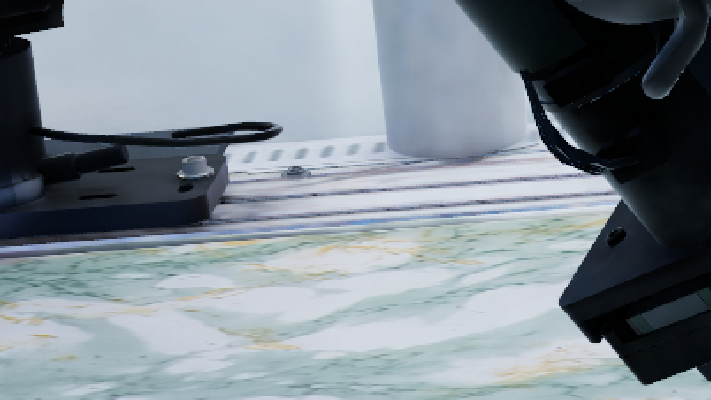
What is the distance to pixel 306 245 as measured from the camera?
1046mm

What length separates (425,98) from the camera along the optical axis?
1.137 m

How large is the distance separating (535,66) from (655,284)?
0.204 feet

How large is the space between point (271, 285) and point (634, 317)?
0.341 metres

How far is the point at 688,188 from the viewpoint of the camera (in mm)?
645

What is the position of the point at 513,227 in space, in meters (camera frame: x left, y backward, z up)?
(-0.059, -1.040, -0.010)

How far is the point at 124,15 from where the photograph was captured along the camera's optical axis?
60.23 inches

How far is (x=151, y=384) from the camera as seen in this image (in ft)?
2.965

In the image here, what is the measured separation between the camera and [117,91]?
4.392ft

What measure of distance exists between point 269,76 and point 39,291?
1.090ft

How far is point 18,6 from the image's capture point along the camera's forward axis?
1.077 meters

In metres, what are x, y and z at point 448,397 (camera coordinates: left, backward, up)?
(-0.029, -0.861, -0.061)

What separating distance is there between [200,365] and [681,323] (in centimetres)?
28.5

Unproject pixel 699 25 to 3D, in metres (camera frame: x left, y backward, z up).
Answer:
(-0.070, -0.571, 0.036)

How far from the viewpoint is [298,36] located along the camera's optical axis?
1422mm

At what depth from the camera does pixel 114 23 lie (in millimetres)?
1508

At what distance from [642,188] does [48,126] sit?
2.172ft
